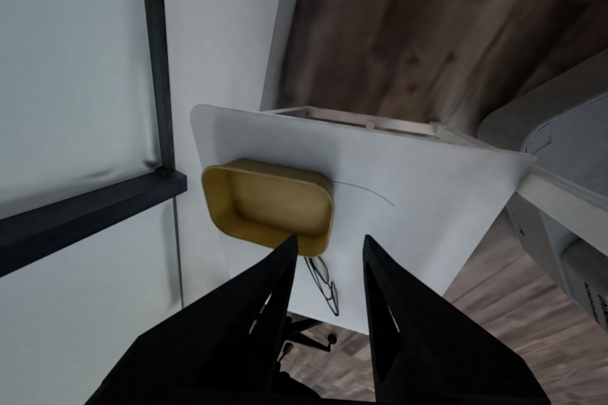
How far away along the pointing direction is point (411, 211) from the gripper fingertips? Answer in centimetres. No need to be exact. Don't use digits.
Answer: twelve centimetres
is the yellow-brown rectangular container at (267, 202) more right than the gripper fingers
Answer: no
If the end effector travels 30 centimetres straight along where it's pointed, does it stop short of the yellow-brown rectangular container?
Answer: no
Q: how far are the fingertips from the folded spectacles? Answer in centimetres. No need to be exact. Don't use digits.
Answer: twenty centimetres
